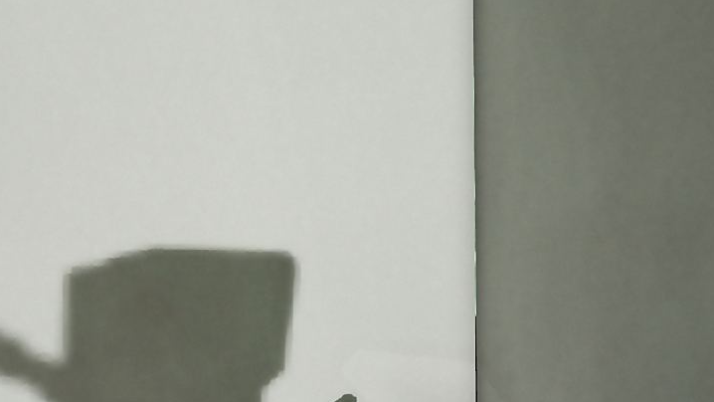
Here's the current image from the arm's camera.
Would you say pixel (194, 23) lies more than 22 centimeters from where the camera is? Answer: Nope.
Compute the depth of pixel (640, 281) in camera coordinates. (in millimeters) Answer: The camera is 78 millimeters from pixel (640, 281).
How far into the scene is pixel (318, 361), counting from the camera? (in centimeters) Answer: Its depth is about 12.1 centimeters.
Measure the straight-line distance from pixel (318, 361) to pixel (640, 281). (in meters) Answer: 0.071 meters
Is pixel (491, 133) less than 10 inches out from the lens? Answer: Yep.
